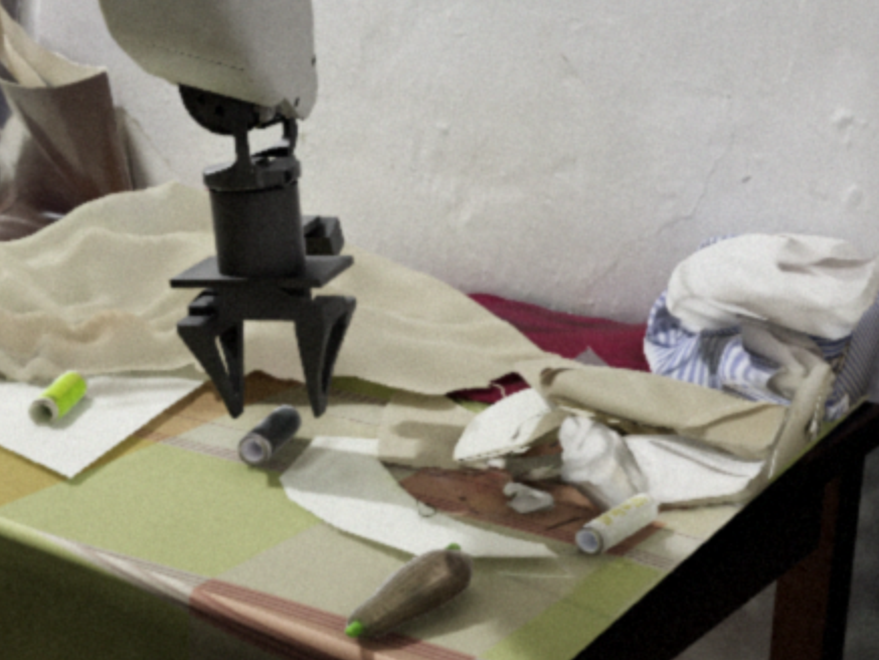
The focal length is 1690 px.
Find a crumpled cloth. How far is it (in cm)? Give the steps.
Pixel: (777, 304)
Edges: (722, 240), (844, 335)
Apparent span = √((844 - 722)² + (335 - 240)²) = 155 px
True span ≈ 10.9 cm
Distance = focal length · true span / apparent span = 1690 · 10.9 / 155 = 118.8 cm
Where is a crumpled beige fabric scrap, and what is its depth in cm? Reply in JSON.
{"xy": [670, 397], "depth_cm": 115.3}
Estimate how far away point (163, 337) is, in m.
1.285
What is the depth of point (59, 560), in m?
0.995
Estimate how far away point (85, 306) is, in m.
1.390
